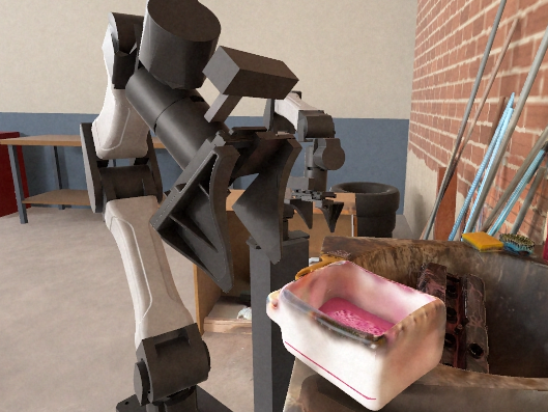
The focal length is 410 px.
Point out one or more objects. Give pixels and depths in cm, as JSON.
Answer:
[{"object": "long grey pole", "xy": [439, 195], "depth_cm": 162.6}]

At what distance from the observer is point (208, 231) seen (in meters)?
0.345

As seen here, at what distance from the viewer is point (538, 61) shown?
1097 millimetres

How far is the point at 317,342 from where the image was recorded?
2.039ft

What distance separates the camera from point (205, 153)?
0.341m

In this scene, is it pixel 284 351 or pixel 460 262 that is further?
pixel 284 351

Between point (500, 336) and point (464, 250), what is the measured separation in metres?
0.258

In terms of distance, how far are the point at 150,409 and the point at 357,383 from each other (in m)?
0.272

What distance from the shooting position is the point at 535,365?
3.127 feet

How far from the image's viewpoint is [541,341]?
0.975 m

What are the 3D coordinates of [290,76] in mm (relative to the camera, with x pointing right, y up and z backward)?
(15, 116, -363)

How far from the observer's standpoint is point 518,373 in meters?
0.974

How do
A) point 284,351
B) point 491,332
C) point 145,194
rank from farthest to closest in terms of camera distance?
1. point 284,351
2. point 491,332
3. point 145,194

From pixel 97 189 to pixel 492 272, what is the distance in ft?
3.474

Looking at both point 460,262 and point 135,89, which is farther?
point 460,262

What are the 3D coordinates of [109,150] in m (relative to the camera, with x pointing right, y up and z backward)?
(-0.219, 0.074, -0.574)

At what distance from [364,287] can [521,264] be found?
0.605m

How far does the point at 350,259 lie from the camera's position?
111.0 cm
